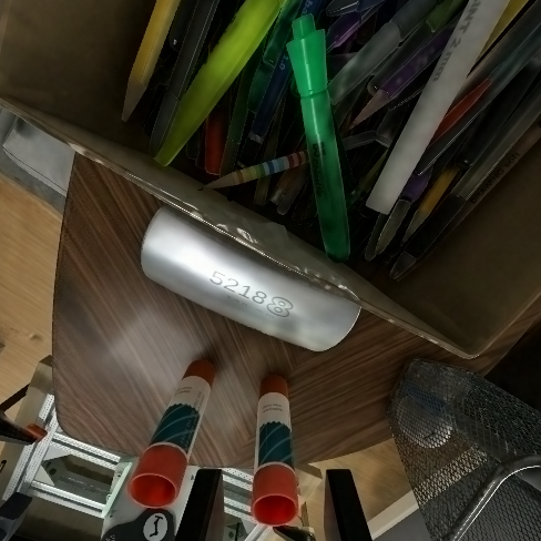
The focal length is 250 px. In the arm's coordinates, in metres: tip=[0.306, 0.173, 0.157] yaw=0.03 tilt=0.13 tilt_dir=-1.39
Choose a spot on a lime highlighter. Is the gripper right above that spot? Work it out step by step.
Lime highlighter: at (208, 81)
Going straight down, the gripper lands at: (272, 319)
Offset right in the picture ~ -0.030 m
Offset up in the picture ~ 0.138 m
Picture right, in the arm's axes = (cos(yaw), sin(yaw)) = (cos(0.03), sin(0.03)) = (1.000, 0.030)
Picture up, in the arm's axes = (-sin(yaw), cos(yaw)) = (-0.030, 1.000)
Move = offset right * picture right + offset up * picture up = -0.030 * (1.000, 0.030) + 0.138 * (-0.030, 1.000) = (-0.034, 0.137) m
Goal = tip + move = (0.306, 0.173) + (-0.034, 0.137) = (0.272, 0.310) m
Length of the move = sqrt((-0.034)**2 + 0.137**2) = 0.141 m
Lined up (within 0.02 m)? 0.141 >= 0.02, so no
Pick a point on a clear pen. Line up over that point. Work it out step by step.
Clear pen: at (487, 163)
Going straight down, the gripper lands at: (272, 319)
Offset right in the picture ~ 0.111 m
Offset up in the picture ~ 0.103 m
Picture right, in the arm's axes = (cos(yaw), sin(yaw)) = (cos(0.03), sin(0.03)) = (1.000, 0.030)
Picture up, in the arm's axes = (-sin(yaw), cos(yaw)) = (-0.030, 1.000)
Move = offset right * picture right + offset up * picture up = 0.111 * (1.000, 0.030) + 0.103 * (-0.030, 1.000) = (0.108, 0.106) m
Goal = tip + move = (0.306, 0.173) + (0.108, 0.106) = (0.414, 0.279) m
Length of the move = sqrt(0.108**2 + 0.106**2) = 0.151 m
Lined up to begin with (within 0.02 m)? 0.151 >= 0.02, so no
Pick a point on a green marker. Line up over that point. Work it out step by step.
Green marker: at (330, 218)
Going straight down, the gripper lands at: (272, 319)
Offset right in the picture ~ 0.034 m
Offset up in the picture ~ 0.074 m
Picture right, in the arm's axes = (cos(yaw), sin(yaw)) = (cos(0.03), sin(0.03)) = (1.000, 0.030)
Picture up, in the arm's axes = (-sin(yaw), cos(yaw)) = (-0.030, 1.000)
Move = offset right * picture right + offset up * picture up = 0.034 * (1.000, 0.030) + 0.074 * (-0.030, 1.000) = (0.032, 0.075) m
Goal = tip + move = (0.306, 0.173) + (0.032, 0.075) = (0.338, 0.248) m
Length of the move = sqrt(0.032**2 + 0.075**2) = 0.082 m
Lined up to begin with (within 0.02 m)? 0.082 >= 0.02, so no
